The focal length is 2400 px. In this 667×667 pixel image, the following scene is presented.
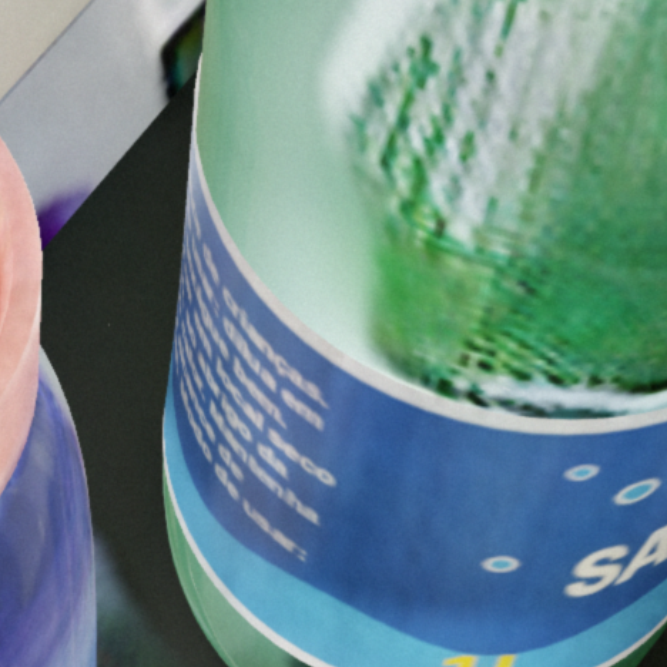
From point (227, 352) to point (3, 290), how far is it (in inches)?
2.65

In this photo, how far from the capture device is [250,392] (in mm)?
325

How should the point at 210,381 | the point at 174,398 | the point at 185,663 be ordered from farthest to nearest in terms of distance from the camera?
the point at 185,663
the point at 174,398
the point at 210,381

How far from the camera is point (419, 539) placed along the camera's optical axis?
32.7 centimetres

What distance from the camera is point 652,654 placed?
428mm

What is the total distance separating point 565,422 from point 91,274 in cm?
18.0

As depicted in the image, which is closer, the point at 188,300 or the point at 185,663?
the point at 188,300

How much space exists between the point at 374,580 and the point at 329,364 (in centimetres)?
5.1

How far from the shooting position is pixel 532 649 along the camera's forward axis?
357mm

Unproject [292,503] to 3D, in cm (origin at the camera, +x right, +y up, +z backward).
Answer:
(-0.6, -2.4, -33.7)

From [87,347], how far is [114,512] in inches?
1.38

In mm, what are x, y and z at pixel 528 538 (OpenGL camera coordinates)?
(26, -28, -324)

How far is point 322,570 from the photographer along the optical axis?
0.346m

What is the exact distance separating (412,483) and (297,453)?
0.019 metres

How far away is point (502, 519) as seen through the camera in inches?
12.56

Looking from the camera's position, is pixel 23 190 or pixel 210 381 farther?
pixel 210 381

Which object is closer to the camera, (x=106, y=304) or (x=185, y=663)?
(x=185, y=663)

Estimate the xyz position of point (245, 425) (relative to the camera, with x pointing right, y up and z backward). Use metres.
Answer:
(-0.012, -0.013, -0.333)

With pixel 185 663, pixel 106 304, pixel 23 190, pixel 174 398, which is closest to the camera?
pixel 23 190

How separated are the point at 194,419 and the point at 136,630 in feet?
0.259

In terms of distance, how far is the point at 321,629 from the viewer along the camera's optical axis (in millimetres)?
361

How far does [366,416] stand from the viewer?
30.6 centimetres

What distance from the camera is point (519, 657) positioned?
359 mm
